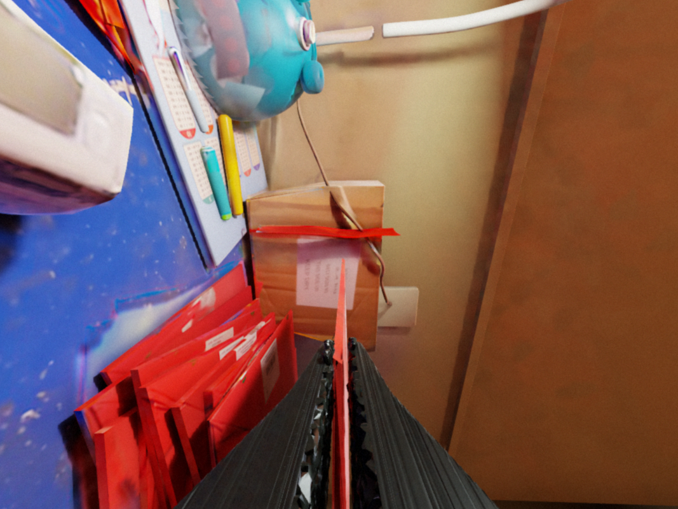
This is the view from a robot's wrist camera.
does the red gift bag near [342, 508] sit closer to the lens than the flat red paper bag near [206, 341] does
[A] Yes [B] No
[A]
If you measured from the camera, would the spot at pixel [223, 300] or the spot at pixel [350, 332] be closer?
[A] the spot at pixel [350, 332] [B] the spot at pixel [223, 300]
[B]
Which sits further from the lens, the spot at pixel [506, 364] or the spot at pixel [591, 149]?
[A] the spot at pixel [506, 364] [B] the spot at pixel [591, 149]
[A]
What distance separates the spot at pixel [367, 188] from the camera?
[A] 30.3 cm [B] 16.6 cm
[A]
Depth ordering question: the spot at pixel [10, 289] in front of the spot at pixel [623, 200] relative to the camera?
[A] No [B] Yes
[B]
